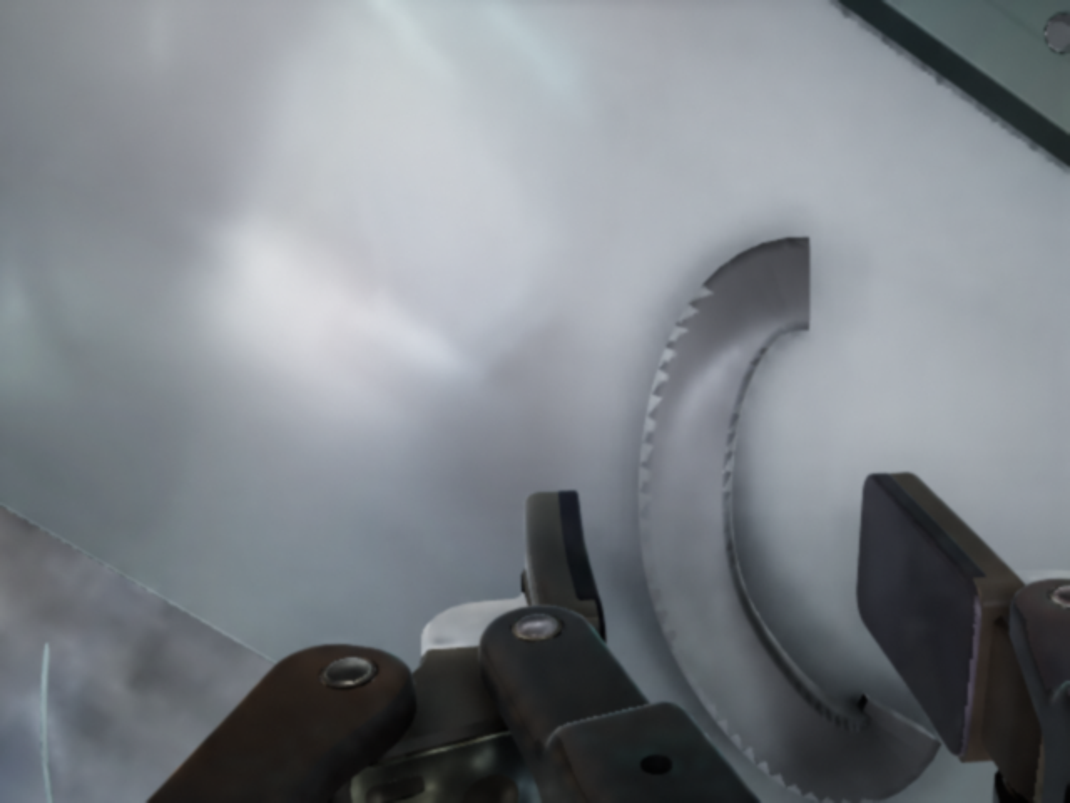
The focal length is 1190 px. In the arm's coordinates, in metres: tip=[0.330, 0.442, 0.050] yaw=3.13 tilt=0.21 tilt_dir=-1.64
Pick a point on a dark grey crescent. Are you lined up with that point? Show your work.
Dark grey crescent: at (684, 566)
Spot straight below the gripper: (684, 498)
Gap right in the picture ≈ -0.001 m
Gap up in the picture ≈ -0.011 m
Picture right, in the arm's axes = (cos(yaw), sin(yaw)) = (cos(3.13), sin(3.13)) = (-1.000, 0.012)
Picture up, in the arm's axes = (-sin(yaw), cos(yaw)) = (-0.012, -1.000)
Move = gap right × picture right + gap up × picture up = -0.001 × (-1.000, 0.012) + (-0.011) × (-0.012, -1.000) = (0.001, 0.011) m
Goal = tip + move = (0.330, 0.442) + (0.001, 0.011) = (0.331, 0.453) m
Distance to move = √(0.001² + 0.011²) = 0.011 m
Lined up (within 0.02 m)? 0.011 < 0.02, so yes
